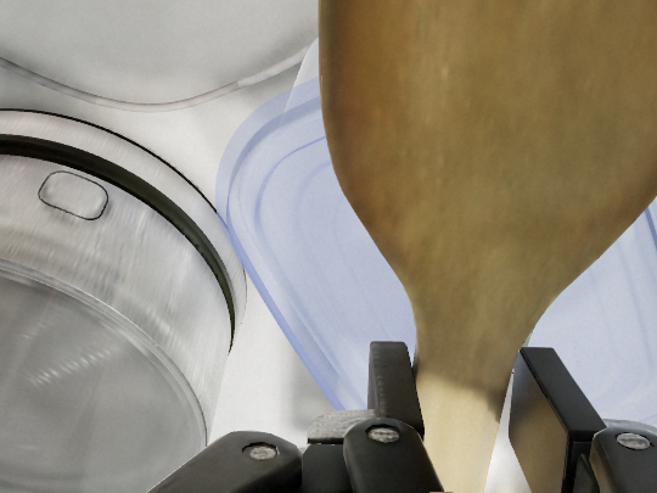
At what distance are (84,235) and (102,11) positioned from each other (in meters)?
0.074

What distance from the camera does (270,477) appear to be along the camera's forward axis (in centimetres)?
11.2

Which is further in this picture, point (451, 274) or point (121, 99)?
point (121, 99)

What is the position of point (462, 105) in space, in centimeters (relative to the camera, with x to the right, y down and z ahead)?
(2.0, -2.1, 12.3)

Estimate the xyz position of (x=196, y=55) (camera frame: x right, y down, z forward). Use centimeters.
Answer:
(-4.4, -6.4, 27.7)

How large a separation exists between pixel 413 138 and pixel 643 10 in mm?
36

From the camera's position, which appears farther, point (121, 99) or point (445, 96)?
point (121, 99)

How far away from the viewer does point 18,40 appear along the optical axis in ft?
0.919

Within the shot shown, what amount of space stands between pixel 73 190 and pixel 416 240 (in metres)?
0.169

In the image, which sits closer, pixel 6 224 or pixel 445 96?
pixel 445 96

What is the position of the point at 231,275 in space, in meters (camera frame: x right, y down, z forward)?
(-0.038, 0.011, 0.321)

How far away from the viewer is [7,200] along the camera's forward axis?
0.262m

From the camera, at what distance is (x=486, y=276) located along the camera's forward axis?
14.4cm

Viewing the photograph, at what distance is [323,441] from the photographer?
5.21 inches

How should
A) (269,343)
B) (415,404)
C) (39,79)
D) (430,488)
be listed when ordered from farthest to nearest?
(269,343)
(39,79)
(415,404)
(430,488)

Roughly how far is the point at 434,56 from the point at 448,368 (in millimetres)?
65

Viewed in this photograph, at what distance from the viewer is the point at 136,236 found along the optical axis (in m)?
0.277

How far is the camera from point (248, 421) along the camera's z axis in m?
0.403

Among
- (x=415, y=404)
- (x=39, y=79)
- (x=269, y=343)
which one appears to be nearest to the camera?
(x=415, y=404)

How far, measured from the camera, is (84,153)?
0.287 m

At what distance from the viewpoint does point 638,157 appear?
128mm

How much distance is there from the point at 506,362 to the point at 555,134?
50 mm

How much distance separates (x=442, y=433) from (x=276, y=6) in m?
0.152
